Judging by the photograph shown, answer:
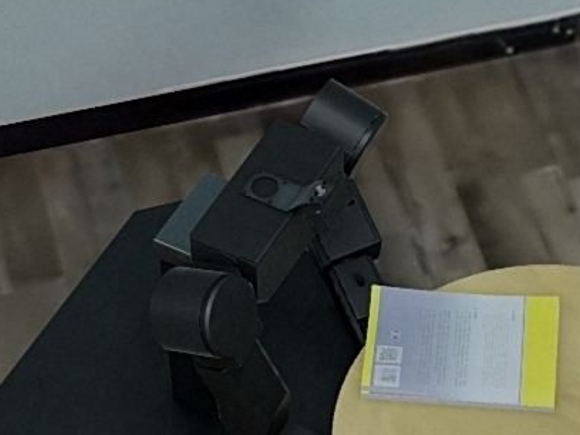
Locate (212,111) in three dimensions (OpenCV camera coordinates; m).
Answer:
(-0.146, -0.200, 4.775)

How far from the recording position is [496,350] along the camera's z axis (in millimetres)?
3469

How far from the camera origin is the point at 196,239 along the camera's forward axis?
3.575 m

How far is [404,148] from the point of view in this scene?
15.467 ft

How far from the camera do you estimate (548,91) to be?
4798 millimetres

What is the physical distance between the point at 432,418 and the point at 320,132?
0.530 m

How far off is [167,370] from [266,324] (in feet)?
0.604

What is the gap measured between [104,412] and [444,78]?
1.153m

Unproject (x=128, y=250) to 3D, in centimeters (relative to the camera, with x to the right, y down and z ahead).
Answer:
(-27.1, 5.6, 424.0)

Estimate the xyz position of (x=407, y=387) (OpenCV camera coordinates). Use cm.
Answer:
(16.0, 23.1, 343.2)

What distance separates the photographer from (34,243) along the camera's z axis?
180.73 inches

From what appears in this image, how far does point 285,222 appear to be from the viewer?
359.3 centimetres

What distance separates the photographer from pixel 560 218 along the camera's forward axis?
459.1cm

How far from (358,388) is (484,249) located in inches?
44.90

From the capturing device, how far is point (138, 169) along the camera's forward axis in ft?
15.421

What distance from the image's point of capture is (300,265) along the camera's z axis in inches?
165.82

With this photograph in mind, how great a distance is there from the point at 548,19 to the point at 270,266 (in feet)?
4.555
